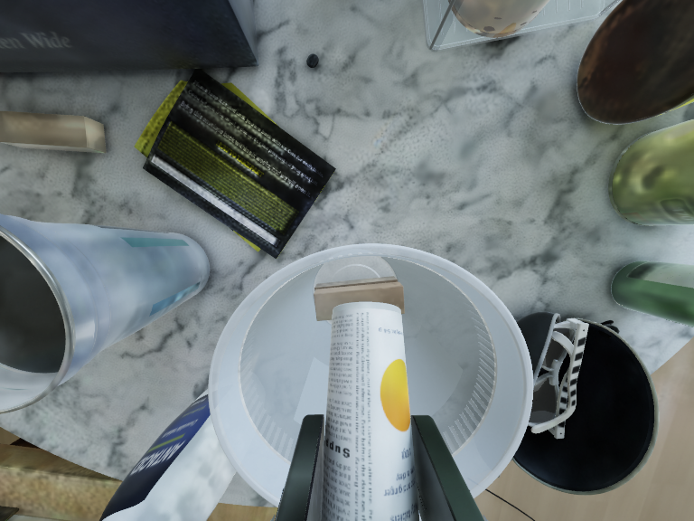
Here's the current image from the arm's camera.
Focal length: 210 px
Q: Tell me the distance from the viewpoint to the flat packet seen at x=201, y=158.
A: 19.0 cm
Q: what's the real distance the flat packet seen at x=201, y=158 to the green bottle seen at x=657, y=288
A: 40.2 cm
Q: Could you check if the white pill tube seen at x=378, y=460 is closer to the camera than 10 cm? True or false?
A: True
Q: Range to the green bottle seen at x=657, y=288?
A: 17.7 cm
